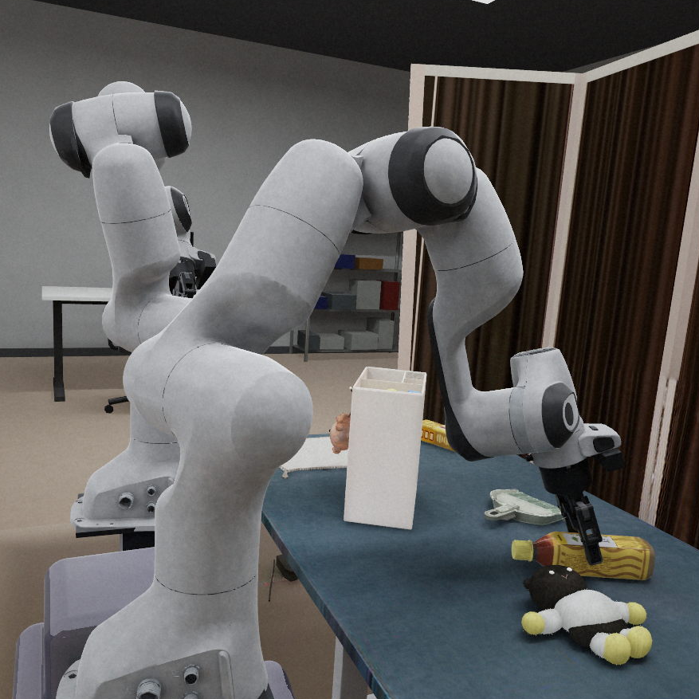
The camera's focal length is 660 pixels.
Of the two, point (x=445, y=436) and the dustpan at (x=512, y=506), which one is farther back?
=> Point (x=445, y=436).
Give me the depth of point (x=312, y=288).
=> ~26.9 in.
Between the dustpan at (x=512, y=506) and point (x=445, y=436), how far is it?
=> ~16.7 in.
I want the one farther from the camera, point (x=170, y=626) or point (x=480, y=226).
=> Point (x=480, y=226).
How far off is point (x=312, y=288) from point (x=501, y=637)?
=> ~21.1 in.
Camera distance of point (x=517, y=523)?
=> ~48.7 in.
